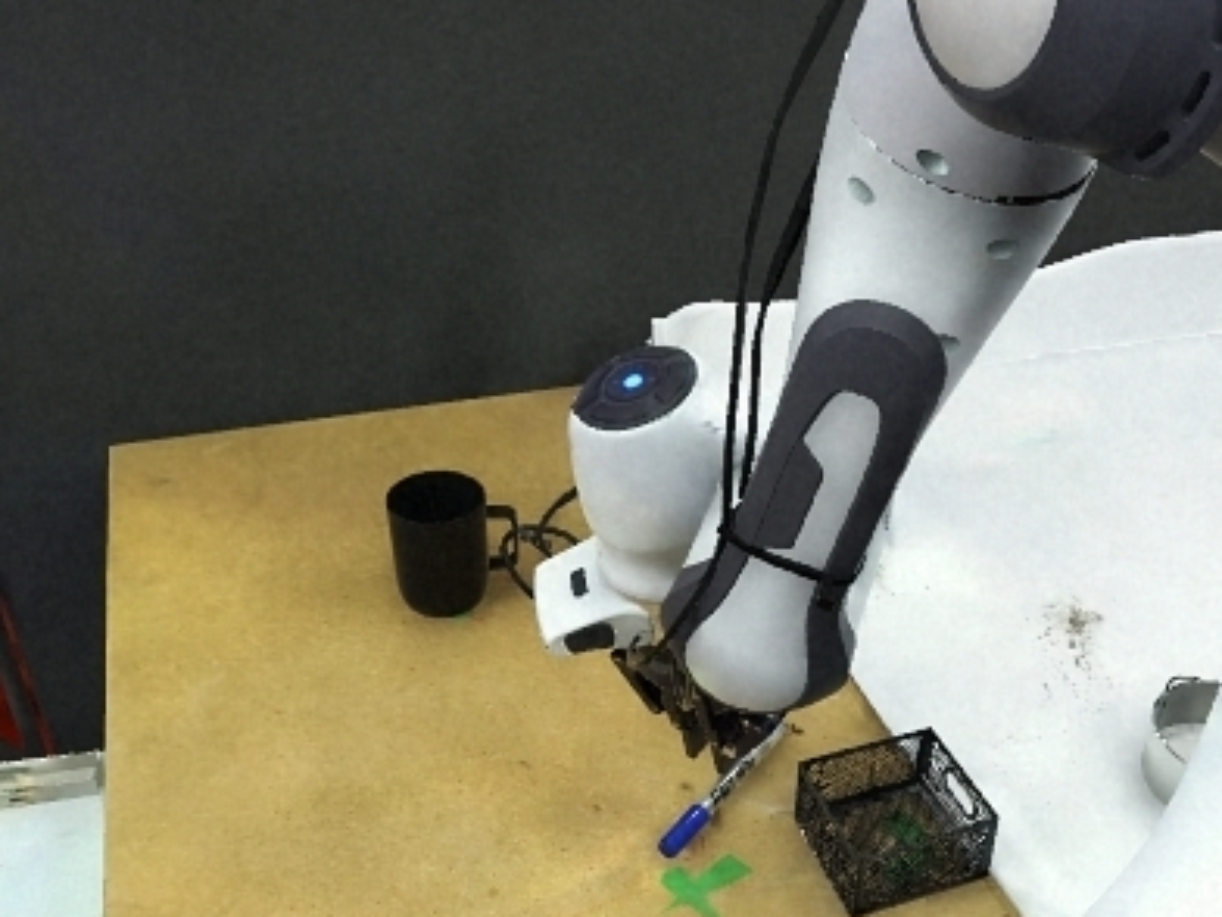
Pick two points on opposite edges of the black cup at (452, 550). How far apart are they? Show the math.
Actual size: about 12.6 cm
Edge pixels: (452, 470), (452, 617)
Size in the image = 617 - 470 = 147 px
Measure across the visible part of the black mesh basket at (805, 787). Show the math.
Actual size: about 11.6 cm
Edge pixels: (873, 742), (922, 898)
Size in the image = sqrt((922 - 873)^2 + (898 - 742)^2) = 164 px
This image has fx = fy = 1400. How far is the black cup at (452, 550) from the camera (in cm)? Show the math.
Depth = focal length * actual size / size in the image = 1400 * 12.6 / 147 = 120.0 cm
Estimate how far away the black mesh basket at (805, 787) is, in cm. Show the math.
Depth = focal length * actual size / size in the image = 1400 * 11.6 / 164 = 99.0 cm
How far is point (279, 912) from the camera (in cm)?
95.0
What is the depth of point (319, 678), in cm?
114.2
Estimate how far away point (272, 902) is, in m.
0.96
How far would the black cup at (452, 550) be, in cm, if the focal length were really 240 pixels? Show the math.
Depth = focal length * actual size / size in the image = 240 * 12.6 / 147 = 20.6 cm
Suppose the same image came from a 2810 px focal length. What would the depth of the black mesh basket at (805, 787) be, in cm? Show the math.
Depth = focal length * actual size / size in the image = 2810 * 11.6 / 164 = 198.8 cm
